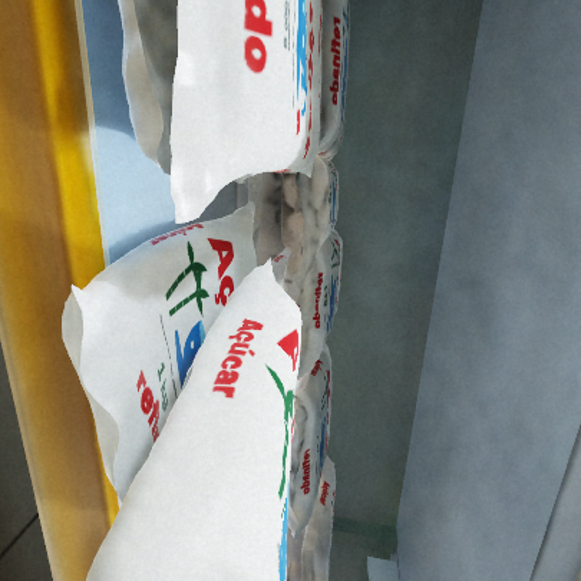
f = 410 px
How far is point (303,300) located from point (309,489)?
A) 23.8 cm B) 46.1 cm C) 89.4 cm
=> A
Need to know if point (198,343) is further from the camera than point (270,390).
A) Yes B) No
=> A
What's the camera depth reading for point (207,258)?
A) 24.6 cm B) 71.0 cm C) 41.8 cm D) 120.7 cm
=> A
Could you estimate how far point (303,300) is from the camera?
A) 13.1 cm B) 23.0 cm C) 7.4 cm D) 40.5 cm
=> D
Point (314,258) — depth?
A) 73.5 cm B) 40.3 cm
=> B
From where this photo was taken, how far away is point (174,3)?
A) 30.9 cm B) 7.8 cm C) 15.5 cm
=> C
